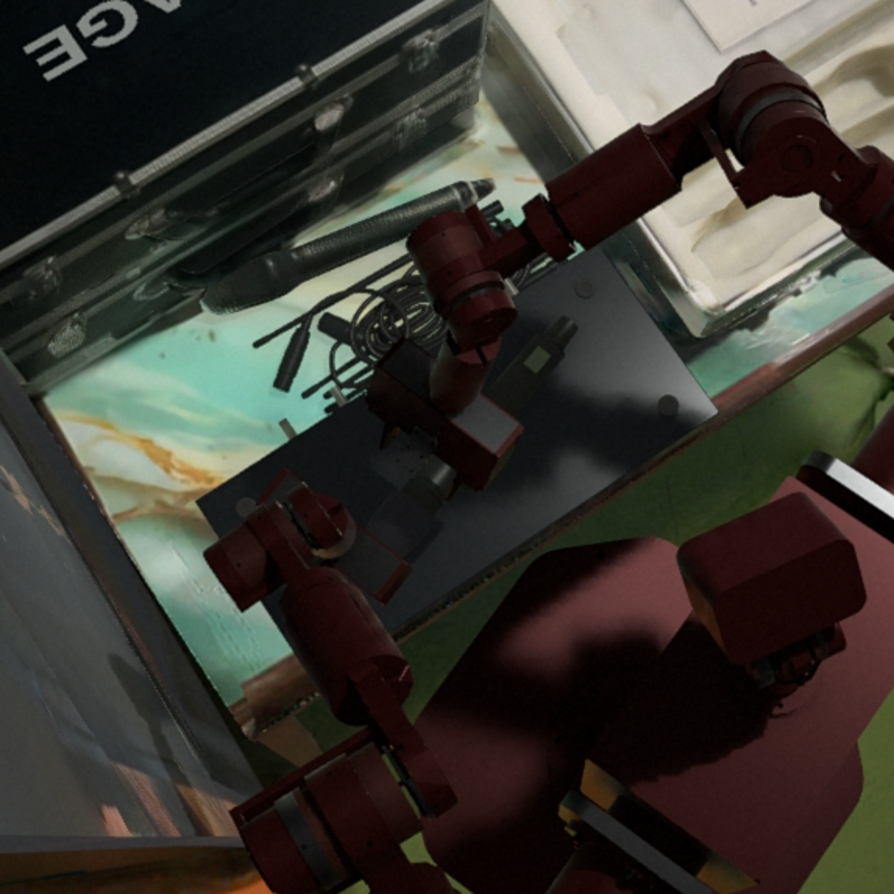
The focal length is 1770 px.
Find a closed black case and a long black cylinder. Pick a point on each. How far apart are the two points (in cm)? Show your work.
Closed black case: at (228, 247), depth: about 184.0 cm
Long black cylinder: at (397, 225), depth: about 187.3 cm
Offset in the image plane: about 17.7 cm
Depth offset = 187.3 - 184.0 = 3.3 cm
Total distance = sqrt(offset in the image plane^2 + depth offset^2) = sqrt(17.7^2 + 3.3^2) = 18.0 cm
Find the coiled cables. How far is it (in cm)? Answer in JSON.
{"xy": [328, 323], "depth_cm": 185.6}
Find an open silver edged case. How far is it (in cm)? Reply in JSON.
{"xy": [651, 256], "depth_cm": 186.0}
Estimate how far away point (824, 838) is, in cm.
243.5
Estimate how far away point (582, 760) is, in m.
2.444
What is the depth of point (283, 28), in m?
1.623
